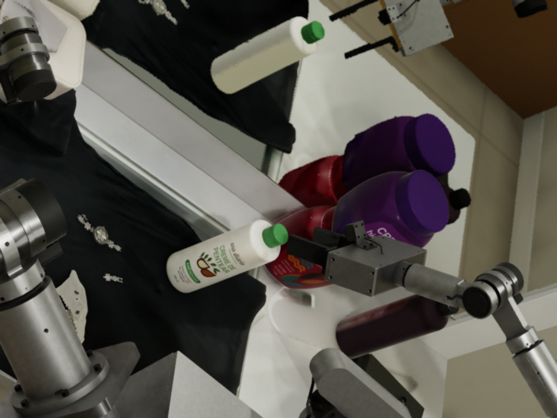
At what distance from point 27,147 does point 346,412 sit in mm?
832

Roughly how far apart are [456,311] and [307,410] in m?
0.928

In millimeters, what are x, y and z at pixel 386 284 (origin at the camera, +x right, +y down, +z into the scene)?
(155, 108, 2455)

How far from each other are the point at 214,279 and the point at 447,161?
412 mm

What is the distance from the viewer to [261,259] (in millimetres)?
2566

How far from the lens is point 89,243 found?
257.6cm

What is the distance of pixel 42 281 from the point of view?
6.275 ft

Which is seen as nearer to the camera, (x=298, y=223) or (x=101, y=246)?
(x=101, y=246)

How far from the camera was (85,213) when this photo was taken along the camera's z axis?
2589 mm

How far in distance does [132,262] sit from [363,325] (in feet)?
1.547

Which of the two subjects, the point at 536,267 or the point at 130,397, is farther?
the point at 536,267

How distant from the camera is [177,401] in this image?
6.396 feet

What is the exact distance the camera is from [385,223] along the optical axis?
2.673 metres

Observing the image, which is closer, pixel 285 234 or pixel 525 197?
pixel 285 234

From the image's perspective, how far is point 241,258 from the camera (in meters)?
2.577

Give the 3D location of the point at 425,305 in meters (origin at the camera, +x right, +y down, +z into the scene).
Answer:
(0.242, 0.158, 2.825)

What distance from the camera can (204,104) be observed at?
266.7cm
